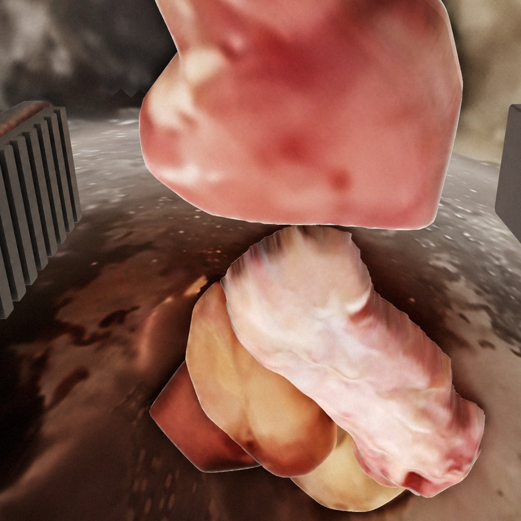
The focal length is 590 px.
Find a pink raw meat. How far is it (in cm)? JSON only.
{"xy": [292, 312], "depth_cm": 30.0}
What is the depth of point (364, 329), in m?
0.300
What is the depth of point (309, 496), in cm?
41.3
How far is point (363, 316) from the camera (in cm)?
30.0
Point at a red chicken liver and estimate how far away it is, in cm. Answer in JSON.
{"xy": [319, 25], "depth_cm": 10.3}
